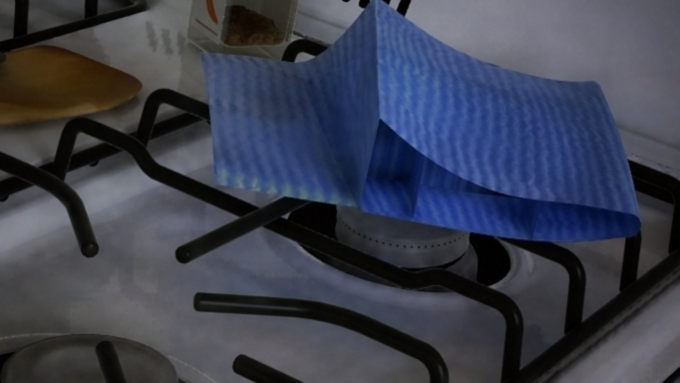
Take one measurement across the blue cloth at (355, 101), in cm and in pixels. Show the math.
True size ≈ 18.9 cm
Endpoints: (203, 72), (624, 152)
Apparent size = √((624 − 203)² + (152 − 72)²) = 429 px
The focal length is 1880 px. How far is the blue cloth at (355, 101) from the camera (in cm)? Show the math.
Depth = focal length × true size ÷ apparent size = 1880 × 18.9 ÷ 429 = 82.8 cm
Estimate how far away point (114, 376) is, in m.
0.581
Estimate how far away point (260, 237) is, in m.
0.818
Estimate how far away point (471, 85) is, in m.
0.790
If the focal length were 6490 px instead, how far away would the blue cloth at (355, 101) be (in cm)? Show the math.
Depth = focal length × true size ÷ apparent size = 6490 × 18.9 ÷ 429 = 285.9 cm
